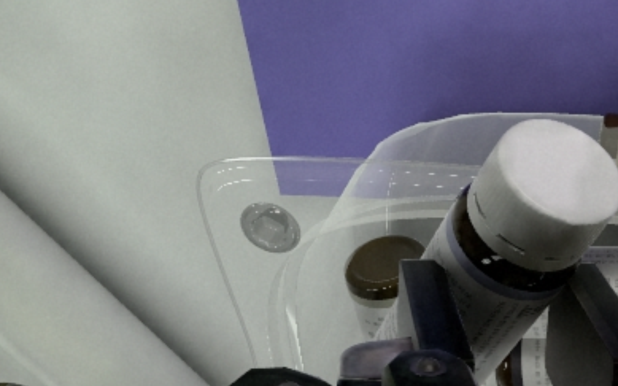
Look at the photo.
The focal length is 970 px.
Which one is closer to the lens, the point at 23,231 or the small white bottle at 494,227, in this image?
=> The small white bottle at 494,227
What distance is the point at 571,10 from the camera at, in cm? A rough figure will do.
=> 22 centimeters
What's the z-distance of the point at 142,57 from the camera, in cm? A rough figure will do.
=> 26 centimeters
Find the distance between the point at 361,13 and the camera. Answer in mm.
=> 234 millimeters
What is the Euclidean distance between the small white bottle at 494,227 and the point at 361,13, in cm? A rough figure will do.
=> 10 centimeters
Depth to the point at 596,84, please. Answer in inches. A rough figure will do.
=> 9 inches
